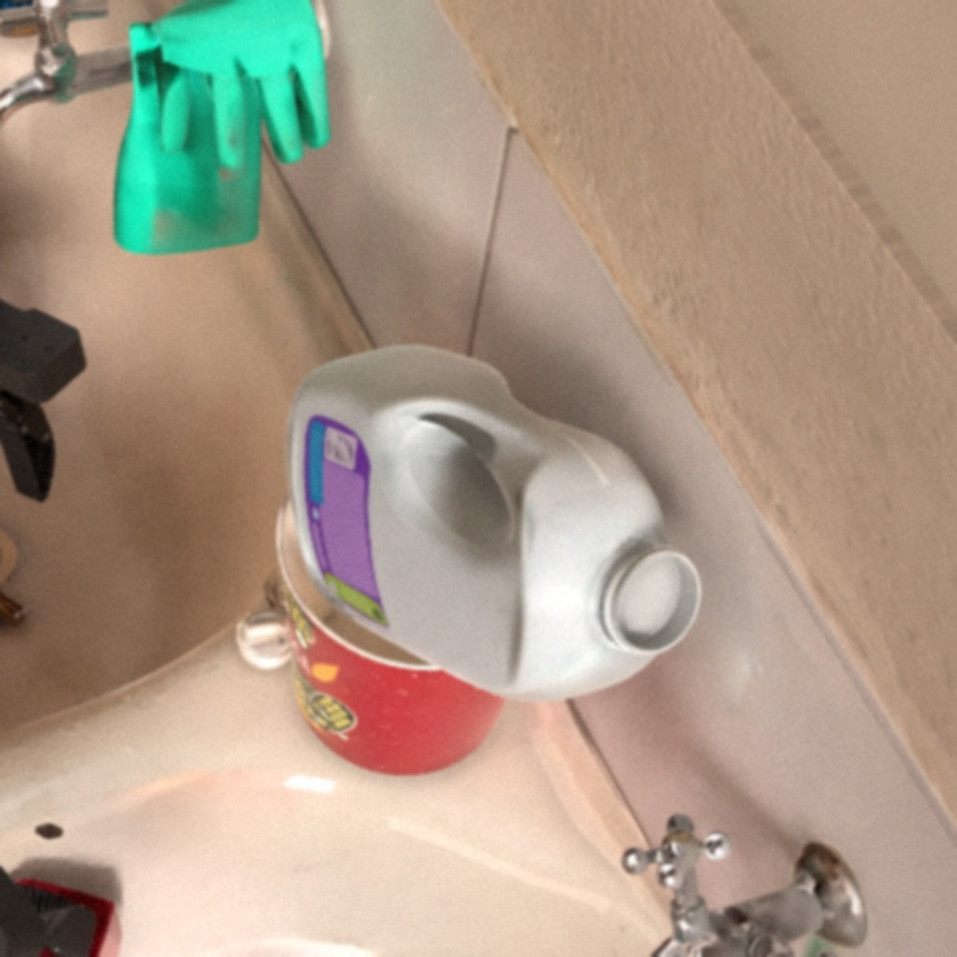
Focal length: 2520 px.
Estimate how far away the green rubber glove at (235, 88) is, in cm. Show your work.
Physical size ≈ 10.7 cm
Endpoints: (157, 94), (326, 82)
Size in the image = √((326 − 157)² + (94 − 82)²) = 169 px
Depth = focal length × physical size / size in the image = 2520 × 10.7 / 169 = 159.6 cm
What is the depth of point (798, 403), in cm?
111.8
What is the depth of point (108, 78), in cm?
151.2
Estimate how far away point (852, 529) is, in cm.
110.5
